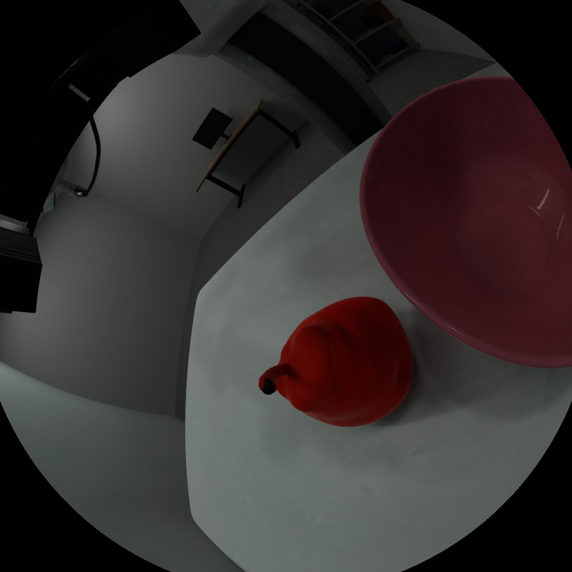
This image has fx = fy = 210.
Q: The red fruit at (337, 382) is how far from the camera?
A) 0.073 m
B) 0.141 m
A: A
Q: how far away is the red fruit at (337, 382) from the surface at (501, 275)
A) 0.260 m
B) 0.111 m
C) 0.170 m
A: B
Q: Please report the distance between the lens and the surface at (501, 275).
A) 0.036 m
B) 0.052 m
C) 0.076 m
D) 0.024 m
A: C
Q: Based on this photo, what's the distance between the surface at (511, 308) and the surface at (425, 196)?
A) 0.085 m
B) 0.179 m
A: A
Q: Can you estimate how far the surface at (387, 265) is from the surface at (285, 46)?
A) 0.228 m
B) 0.477 m
C) 0.690 m
D) 0.329 m
A: B
Q: quick check: the surface at (511, 308) or the surface at (285, 46) closer to cam?
A) the surface at (511, 308)
B) the surface at (285, 46)
A: A
